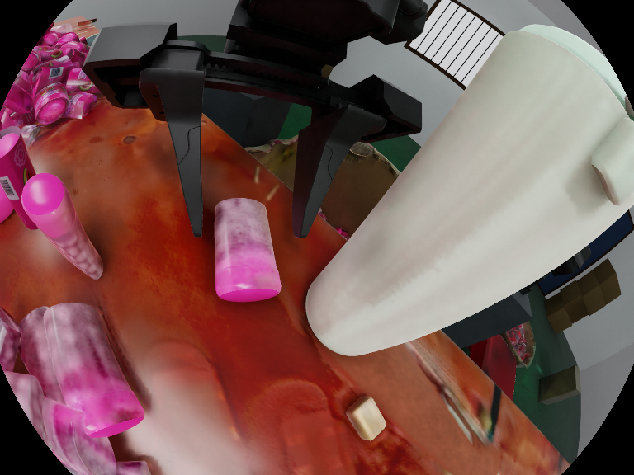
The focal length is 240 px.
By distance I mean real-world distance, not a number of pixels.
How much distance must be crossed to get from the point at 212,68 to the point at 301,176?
0.260ft

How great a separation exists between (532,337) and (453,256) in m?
1.928

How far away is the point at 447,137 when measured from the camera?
0.057m

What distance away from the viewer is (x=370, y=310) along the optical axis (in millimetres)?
90

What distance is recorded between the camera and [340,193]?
24.51 inches

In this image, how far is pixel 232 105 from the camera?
29.6cm

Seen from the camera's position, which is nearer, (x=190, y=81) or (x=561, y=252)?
(x=561, y=252)

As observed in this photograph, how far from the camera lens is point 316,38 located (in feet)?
0.273

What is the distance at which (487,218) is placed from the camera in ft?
0.159

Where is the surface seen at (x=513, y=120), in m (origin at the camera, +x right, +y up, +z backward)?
(0.046, 0.028, -0.037)

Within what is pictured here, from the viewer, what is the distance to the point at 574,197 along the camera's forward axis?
3.0 centimetres

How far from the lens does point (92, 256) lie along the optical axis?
0.082m

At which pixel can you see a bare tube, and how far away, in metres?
(243, 231), 0.131 metres

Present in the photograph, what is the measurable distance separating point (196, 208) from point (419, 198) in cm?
9.1

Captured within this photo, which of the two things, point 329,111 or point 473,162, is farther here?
point 329,111

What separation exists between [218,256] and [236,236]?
1.6 centimetres

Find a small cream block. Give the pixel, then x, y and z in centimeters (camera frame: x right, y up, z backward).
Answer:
(361, 409), at (2.6, -10.0, -10.9)

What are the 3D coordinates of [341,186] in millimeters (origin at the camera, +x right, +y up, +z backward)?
(64, 134, -609)

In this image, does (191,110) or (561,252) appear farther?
(191,110)
